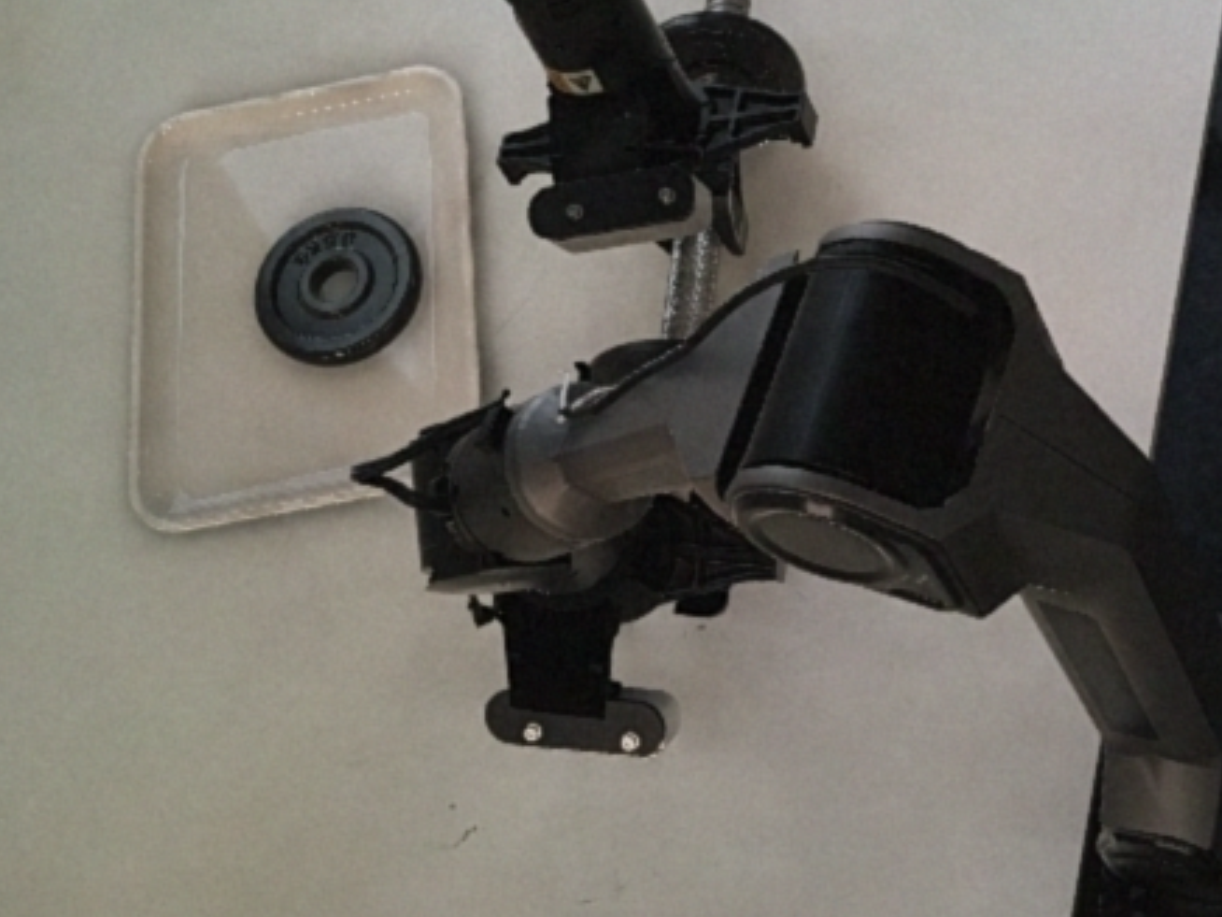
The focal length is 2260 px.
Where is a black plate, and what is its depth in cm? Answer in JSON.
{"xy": [287, 309], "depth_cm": 123.1}
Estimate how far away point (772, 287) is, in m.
0.691
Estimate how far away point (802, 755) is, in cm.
108.1
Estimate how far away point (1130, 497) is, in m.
0.676
